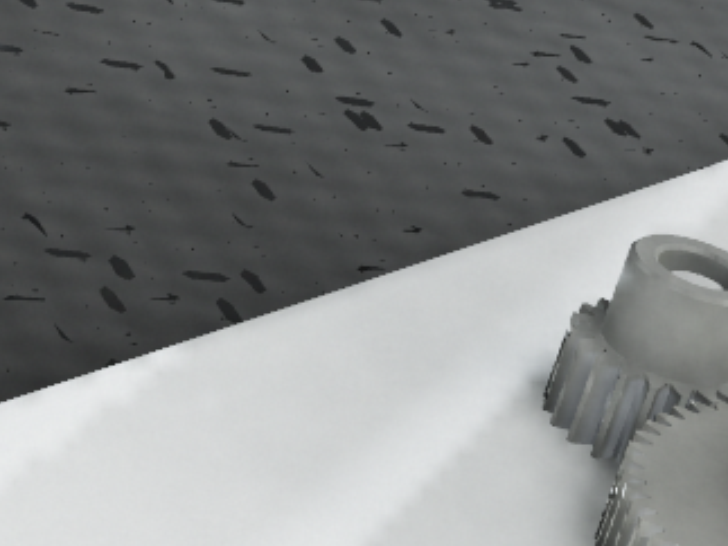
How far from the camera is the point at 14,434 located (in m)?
0.349

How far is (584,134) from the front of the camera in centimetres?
49.1

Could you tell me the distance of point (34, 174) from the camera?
16.73 inches

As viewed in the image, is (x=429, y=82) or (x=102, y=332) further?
(x=429, y=82)

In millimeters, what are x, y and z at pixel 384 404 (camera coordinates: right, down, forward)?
(2, 14, 379)

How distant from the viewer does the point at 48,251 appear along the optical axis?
1.334 ft

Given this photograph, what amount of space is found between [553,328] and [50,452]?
8.3 centimetres

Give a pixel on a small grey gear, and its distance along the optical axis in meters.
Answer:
[659,337], 0.379 meters

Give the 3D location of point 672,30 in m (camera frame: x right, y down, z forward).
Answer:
(0.047, -0.037, 0.541)

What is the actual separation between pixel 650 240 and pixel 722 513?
41 millimetres

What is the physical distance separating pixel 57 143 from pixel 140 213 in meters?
0.018

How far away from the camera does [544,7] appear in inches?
20.99

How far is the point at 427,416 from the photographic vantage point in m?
0.380

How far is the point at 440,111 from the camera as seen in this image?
482mm

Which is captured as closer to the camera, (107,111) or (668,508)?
(668,508)

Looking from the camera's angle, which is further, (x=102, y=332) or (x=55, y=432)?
(x=102, y=332)

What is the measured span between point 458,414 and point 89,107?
0.088 meters

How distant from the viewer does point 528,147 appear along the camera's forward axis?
0.480 m
